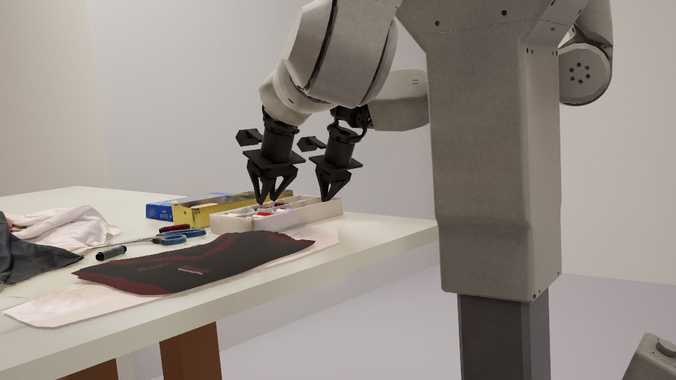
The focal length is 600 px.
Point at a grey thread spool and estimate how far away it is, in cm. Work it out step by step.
Position in the image: (107, 253)
Edges: (95, 258), (126, 248)
Span in pixels = sqrt((126 - 95)^2 + (258 - 248)^2) = 33 px
Actual span ≈ 5.7 cm
Distance = focal length * actual span / span in pixels = 600 * 5.7 / 33 = 103.6 cm
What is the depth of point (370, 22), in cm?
60.4
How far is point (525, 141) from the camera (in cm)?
87.0
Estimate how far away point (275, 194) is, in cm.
117.4
